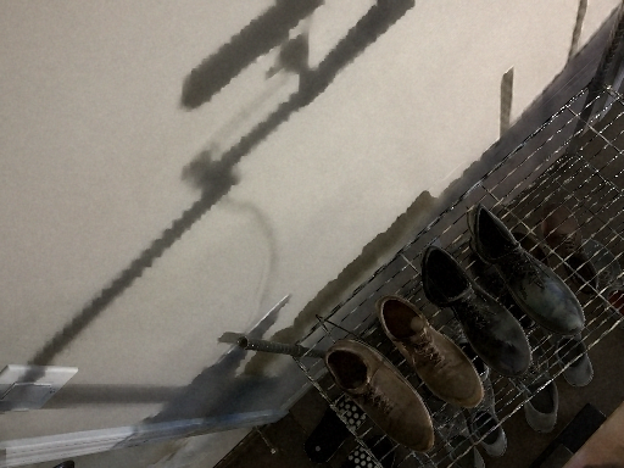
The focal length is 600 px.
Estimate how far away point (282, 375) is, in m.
1.581
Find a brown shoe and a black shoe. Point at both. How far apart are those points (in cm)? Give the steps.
Brown shoe: pixel (378, 386), depth ≈ 119.4 cm
Black shoe: pixel (506, 340), depth ≈ 114.5 cm
Gap across the image ≈ 26.1 cm
Depth gap = 119.4 - 114.5 = 4.9 cm
Total distance = √(gap across the image² + depth gap²) = √(26.1² + 4.9²) = 26.6 cm
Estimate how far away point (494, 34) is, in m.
0.924
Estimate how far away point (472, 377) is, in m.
1.183
